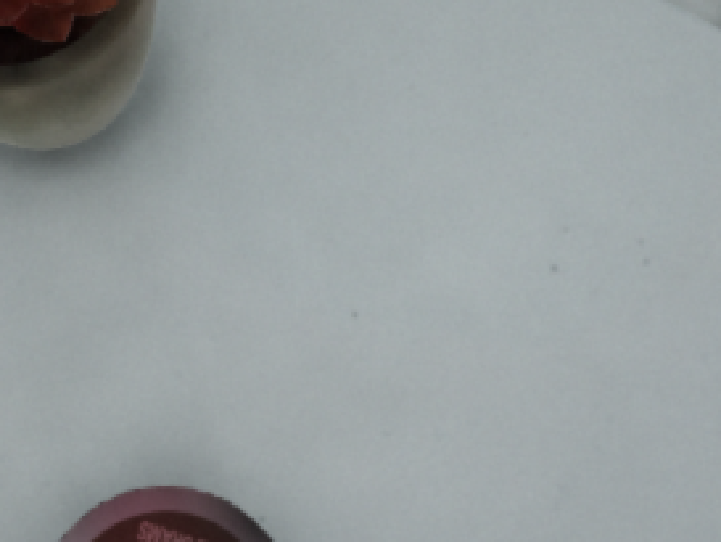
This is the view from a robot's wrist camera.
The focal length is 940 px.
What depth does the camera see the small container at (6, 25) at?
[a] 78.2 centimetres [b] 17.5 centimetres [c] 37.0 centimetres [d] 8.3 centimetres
b
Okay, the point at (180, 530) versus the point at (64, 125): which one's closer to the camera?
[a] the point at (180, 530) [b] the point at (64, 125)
a
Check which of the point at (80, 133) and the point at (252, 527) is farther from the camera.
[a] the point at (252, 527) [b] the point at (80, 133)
b
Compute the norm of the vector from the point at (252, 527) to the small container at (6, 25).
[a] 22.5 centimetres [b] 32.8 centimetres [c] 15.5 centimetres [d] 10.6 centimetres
d
